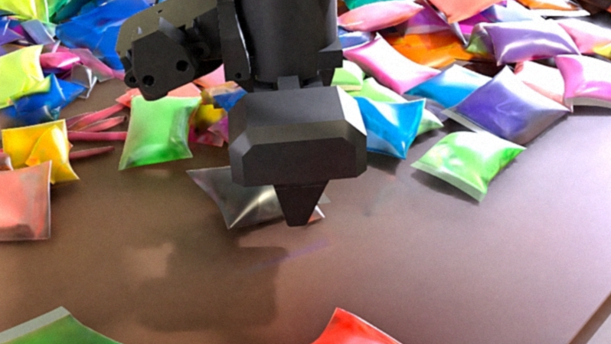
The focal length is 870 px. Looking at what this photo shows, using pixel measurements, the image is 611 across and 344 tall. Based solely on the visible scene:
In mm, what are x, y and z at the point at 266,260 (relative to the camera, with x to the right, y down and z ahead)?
(-22, 51, 502)

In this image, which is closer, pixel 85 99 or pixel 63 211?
pixel 63 211

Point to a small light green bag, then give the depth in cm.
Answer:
(468, 163), 54.5 cm

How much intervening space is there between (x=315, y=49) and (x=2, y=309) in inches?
8.69

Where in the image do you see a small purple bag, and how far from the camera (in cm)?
(492, 116), 59.6 cm

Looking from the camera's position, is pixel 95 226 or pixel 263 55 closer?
pixel 263 55

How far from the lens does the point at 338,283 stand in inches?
19.03

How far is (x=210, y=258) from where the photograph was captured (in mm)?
504

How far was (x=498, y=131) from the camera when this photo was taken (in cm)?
59.0

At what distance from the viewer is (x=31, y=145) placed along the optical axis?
57.5 cm

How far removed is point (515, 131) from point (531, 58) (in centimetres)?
10.5

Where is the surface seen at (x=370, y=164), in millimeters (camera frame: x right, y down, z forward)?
(43, -5, 584)

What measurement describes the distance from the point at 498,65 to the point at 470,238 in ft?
0.65

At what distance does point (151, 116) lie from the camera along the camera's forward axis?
0.59m

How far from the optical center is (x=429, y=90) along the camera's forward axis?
2.094 feet

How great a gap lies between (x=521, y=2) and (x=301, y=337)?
0.43 m

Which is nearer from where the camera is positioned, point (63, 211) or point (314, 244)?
point (314, 244)

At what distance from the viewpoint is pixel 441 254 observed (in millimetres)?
502

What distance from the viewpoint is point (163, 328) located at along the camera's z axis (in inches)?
17.96
